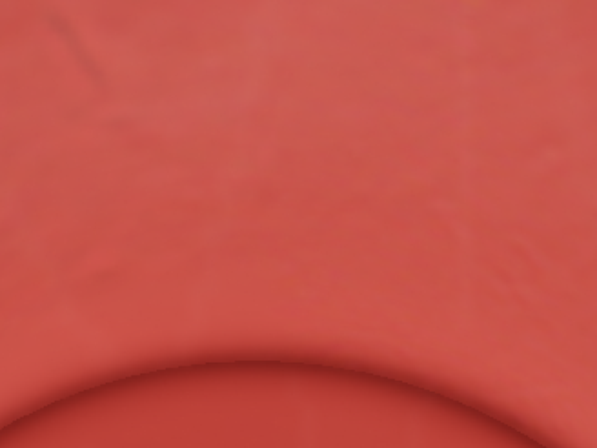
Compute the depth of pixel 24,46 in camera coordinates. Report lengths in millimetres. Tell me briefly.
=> Pixel 24,46 lies at roughly 83 millimetres from the camera.
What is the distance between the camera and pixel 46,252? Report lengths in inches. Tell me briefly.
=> The camera sees pixel 46,252 at a depth of 3.8 inches.
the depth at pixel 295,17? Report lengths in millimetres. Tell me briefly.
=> The distance from the camera to pixel 295,17 is 86 millimetres.
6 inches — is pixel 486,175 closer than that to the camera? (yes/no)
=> Yes.
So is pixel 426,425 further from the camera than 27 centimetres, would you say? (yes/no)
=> No.
